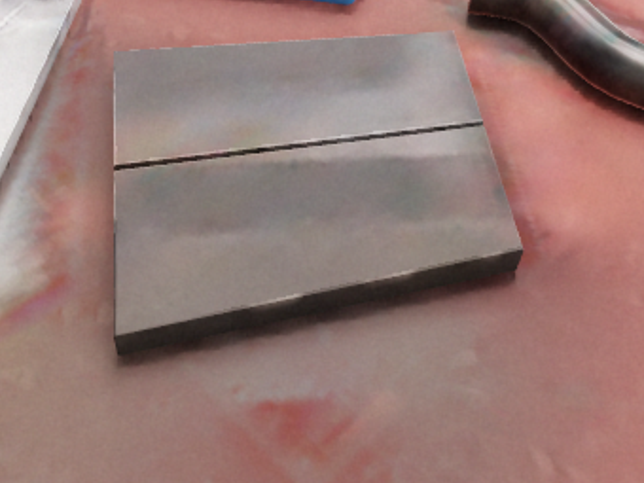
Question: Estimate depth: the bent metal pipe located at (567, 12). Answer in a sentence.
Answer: The camera is separated from the bent metal pipe located at (567, 12) by 39.3cm.

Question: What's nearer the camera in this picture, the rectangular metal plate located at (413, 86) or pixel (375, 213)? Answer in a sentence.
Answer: Comparing the rectangular metal plate located at (413, 86) and pixel (375, 213), the smaller distance from the camera belongs to pixel (375, 213).

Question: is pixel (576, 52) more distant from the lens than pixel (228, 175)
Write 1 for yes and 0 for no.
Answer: 1

